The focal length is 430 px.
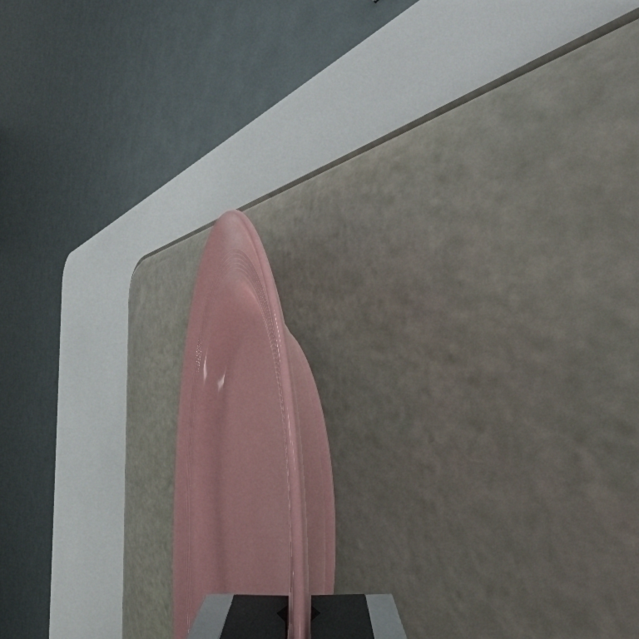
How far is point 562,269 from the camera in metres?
0.113

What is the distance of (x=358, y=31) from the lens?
4.046 ft

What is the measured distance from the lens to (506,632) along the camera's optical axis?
0.387 ft

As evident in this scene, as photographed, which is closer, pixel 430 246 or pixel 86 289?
pixel 430 246

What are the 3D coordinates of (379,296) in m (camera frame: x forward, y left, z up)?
(0.156, -0.022, 0.008)

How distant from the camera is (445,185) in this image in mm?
140

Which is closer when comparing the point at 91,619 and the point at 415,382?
the point at 415,382

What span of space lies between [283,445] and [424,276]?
72 mm

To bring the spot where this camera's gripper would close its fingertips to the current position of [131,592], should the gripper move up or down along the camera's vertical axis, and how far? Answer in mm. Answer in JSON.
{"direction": "down", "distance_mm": 129}

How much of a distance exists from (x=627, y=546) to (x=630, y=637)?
0.020 m

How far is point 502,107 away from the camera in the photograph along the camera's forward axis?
129 mm

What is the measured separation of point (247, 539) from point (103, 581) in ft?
1.332

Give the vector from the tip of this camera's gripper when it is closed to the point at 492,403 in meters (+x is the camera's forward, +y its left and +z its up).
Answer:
(0.045, -0.053, 0.033)

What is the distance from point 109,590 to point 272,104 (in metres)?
1.483

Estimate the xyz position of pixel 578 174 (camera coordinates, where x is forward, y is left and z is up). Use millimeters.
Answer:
(112, -67, 38)

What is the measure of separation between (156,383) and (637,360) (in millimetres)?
259

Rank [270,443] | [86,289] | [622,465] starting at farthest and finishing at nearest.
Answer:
[86,289] → [270,443] → [622,465]

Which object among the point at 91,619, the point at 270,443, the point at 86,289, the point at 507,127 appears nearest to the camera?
the point at 507,127

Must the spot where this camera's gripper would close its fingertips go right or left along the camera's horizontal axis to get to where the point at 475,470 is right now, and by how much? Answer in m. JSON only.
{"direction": "right", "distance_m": 0.050}

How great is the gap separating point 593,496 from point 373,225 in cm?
10.7

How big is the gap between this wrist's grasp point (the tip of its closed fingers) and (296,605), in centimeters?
2.0

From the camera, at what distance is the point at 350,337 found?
0.165 meters

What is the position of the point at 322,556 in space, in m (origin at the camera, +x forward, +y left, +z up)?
(0.098, -0.001, -0.054)

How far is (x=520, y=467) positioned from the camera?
118 millimetres

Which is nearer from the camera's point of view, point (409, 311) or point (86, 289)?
point (409, 311)

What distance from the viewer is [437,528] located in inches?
5.29

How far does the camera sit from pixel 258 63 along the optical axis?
1.585 meters
